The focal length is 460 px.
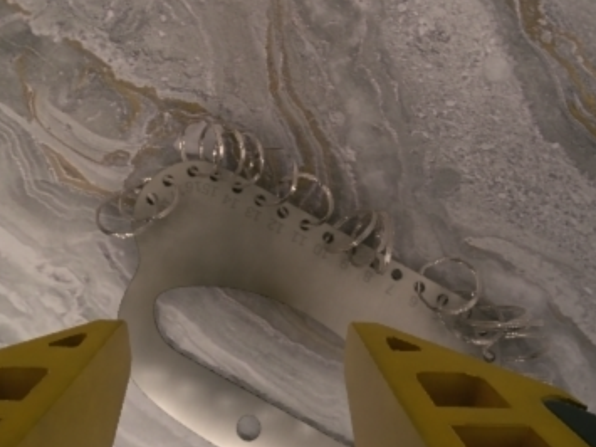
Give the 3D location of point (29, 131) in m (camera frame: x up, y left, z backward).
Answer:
(0.034, 0.101, -0.160)

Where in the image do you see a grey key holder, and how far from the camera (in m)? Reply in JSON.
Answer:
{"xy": [172, 237], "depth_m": 0.164}

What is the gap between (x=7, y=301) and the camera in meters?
0.157

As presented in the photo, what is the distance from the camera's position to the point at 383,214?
0.165 metres

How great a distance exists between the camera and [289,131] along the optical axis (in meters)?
0.178

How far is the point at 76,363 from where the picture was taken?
0.073m

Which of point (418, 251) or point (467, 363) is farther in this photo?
point (418, 251)

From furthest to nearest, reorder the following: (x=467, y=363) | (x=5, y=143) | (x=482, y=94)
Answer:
(x=482, y=94), (x=5, y=143), (x=467, y=363)

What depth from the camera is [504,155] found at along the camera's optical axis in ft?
0.636

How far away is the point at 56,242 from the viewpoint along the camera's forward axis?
160mm

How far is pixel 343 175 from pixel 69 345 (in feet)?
0.399

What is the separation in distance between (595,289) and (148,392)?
0.569ft

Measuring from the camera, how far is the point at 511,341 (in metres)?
0.190

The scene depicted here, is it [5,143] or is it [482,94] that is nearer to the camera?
[5,143]

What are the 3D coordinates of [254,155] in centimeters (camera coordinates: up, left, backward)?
(2.6, 1.7, -17.0)

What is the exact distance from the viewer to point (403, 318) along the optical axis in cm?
17.8

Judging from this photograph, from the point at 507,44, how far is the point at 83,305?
0.656ft

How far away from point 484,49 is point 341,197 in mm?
90
